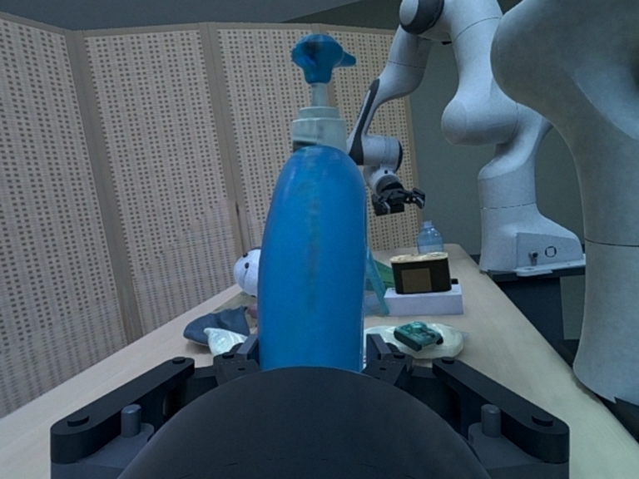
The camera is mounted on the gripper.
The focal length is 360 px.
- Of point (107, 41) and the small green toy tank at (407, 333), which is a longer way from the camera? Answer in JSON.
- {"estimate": "point (107, 41)"}
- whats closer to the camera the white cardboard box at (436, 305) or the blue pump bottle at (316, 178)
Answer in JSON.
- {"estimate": "blue pump bottle"}
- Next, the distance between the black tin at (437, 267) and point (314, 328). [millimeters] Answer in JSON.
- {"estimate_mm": 490}
